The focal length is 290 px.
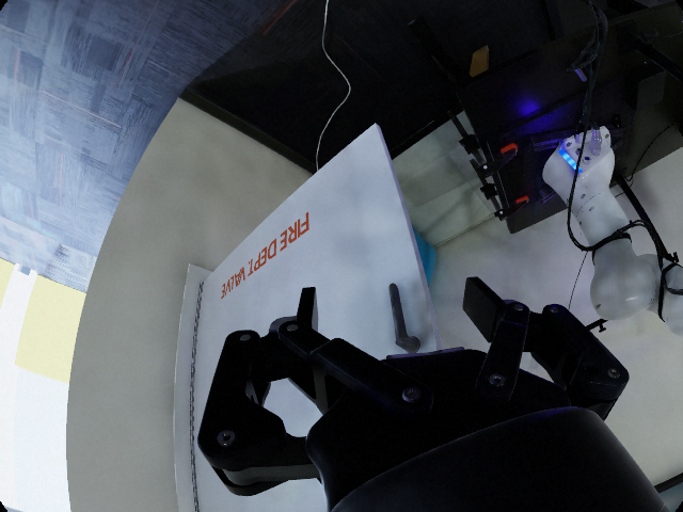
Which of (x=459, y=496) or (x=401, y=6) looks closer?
(x=459, y=496)

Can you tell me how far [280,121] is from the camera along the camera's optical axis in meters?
1.307

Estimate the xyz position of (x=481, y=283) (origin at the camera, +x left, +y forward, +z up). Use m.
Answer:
(-0.076, 0.145, -0.015)

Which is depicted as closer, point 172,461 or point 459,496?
point 459,496

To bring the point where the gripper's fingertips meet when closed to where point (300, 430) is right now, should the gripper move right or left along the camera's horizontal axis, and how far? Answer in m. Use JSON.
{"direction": "left", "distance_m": 0.080}

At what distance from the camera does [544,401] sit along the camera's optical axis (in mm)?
64

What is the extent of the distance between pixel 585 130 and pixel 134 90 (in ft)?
5.467

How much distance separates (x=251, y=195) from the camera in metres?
1.104

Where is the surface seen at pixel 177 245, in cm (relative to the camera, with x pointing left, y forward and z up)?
(49.3, 77.7, 3.1)

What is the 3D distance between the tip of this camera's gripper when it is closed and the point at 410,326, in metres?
0.108

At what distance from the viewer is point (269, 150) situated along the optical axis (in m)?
1.322

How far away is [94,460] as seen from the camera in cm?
35.2

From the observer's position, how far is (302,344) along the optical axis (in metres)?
0.100

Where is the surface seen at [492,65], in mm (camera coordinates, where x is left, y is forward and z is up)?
(-739, 1069, 932)

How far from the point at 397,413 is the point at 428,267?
1.497 meters

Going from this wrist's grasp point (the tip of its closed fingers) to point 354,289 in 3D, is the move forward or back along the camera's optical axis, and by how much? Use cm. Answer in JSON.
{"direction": "forward", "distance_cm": 15.9}

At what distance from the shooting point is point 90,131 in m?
1.073

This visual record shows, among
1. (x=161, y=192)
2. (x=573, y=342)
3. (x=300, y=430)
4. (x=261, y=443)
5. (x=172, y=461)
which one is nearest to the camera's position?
(x=261, y=443)

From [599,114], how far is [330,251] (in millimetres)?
693

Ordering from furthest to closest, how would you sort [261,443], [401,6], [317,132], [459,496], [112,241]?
1. [317,132]
2. [401,6]
3. [112,241]
4. [261,443]
5. [459,496]

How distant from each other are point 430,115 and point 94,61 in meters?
1.721

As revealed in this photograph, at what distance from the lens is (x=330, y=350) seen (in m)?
0.090

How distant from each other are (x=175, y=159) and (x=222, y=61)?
0.513 m

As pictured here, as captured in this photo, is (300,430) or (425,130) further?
(425,130)

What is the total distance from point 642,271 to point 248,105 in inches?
59.71

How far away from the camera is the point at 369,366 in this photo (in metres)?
0.081

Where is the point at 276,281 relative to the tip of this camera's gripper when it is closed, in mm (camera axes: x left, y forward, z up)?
(134, 293, -22)
